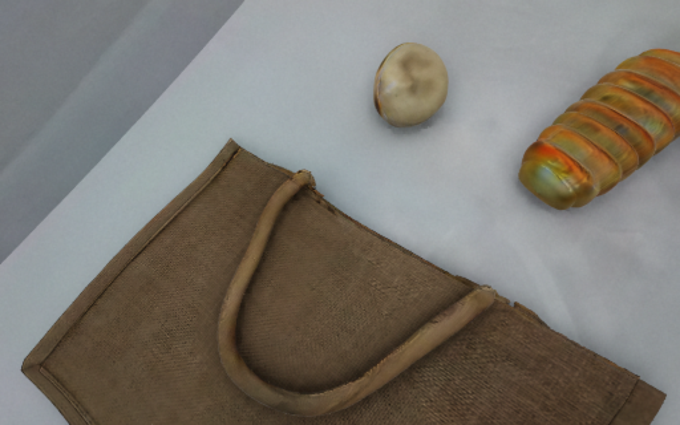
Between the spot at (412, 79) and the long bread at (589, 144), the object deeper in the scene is the spot at (412, 79).
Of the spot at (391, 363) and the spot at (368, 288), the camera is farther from the spot at (368, 288).
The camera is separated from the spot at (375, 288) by 27 cm.
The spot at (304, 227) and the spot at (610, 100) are 25 cm apart.
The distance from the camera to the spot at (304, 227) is 30 cm.
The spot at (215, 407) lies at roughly 27 cm from the camera.
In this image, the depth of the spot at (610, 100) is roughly 25 cm.
